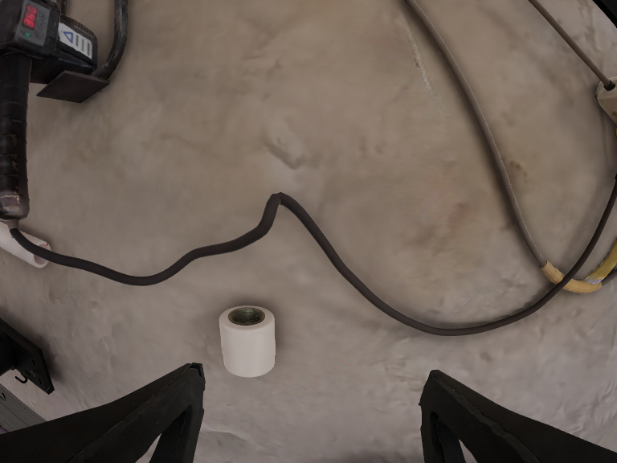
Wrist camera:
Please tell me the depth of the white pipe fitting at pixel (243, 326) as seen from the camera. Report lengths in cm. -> 20.7 centimetres
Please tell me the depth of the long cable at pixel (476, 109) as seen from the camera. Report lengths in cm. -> 18.6 centimetres
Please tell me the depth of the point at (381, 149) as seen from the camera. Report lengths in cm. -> 20.8 centimetres
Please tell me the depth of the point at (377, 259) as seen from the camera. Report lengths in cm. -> 22.4 centimetres
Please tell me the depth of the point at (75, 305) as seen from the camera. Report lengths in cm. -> 27.9 centimetres
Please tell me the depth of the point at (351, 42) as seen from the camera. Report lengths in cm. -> 19.4 centimetres
